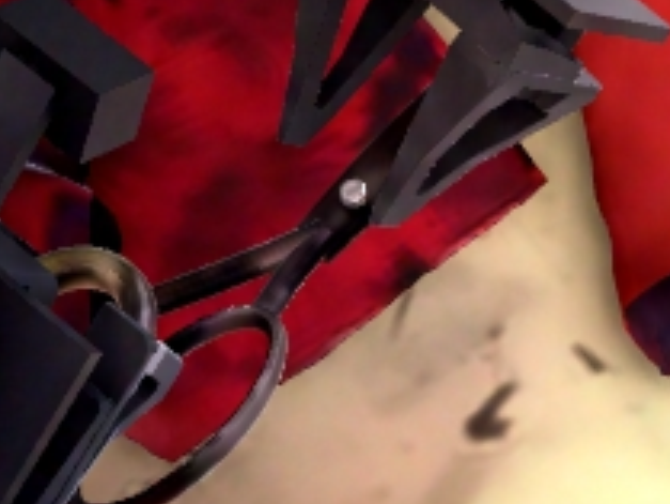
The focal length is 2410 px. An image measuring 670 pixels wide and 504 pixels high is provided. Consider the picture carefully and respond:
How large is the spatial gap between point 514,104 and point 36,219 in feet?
0.695

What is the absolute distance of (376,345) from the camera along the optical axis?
90.8 cm

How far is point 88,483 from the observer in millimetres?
891

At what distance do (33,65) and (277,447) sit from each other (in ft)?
0.900

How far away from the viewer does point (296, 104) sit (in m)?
0.761

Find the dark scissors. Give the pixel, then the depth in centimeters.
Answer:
(306, 255), 77.4 centimeters

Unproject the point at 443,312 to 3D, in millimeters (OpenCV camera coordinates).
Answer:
(41, 23, 913)

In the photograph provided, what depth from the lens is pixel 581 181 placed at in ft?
3.069

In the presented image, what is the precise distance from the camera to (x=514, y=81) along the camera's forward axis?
27.87 inches

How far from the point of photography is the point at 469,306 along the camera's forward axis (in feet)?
2.996

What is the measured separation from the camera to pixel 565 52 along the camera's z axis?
0.736 metres

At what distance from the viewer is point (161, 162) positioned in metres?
0.947

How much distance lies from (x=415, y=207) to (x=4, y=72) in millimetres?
161

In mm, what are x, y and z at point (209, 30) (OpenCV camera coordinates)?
(-50, -89, 976)
